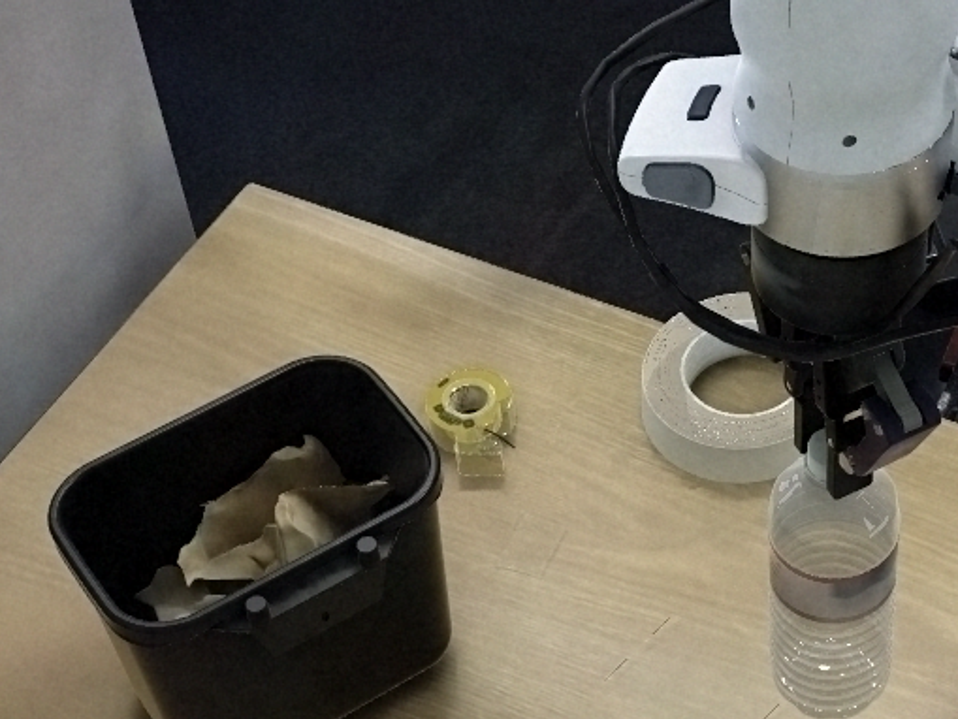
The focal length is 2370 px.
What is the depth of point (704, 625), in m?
1.37
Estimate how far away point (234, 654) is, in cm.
122.0
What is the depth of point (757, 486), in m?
1.44
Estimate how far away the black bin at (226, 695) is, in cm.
121.3
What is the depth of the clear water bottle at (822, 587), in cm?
116.6
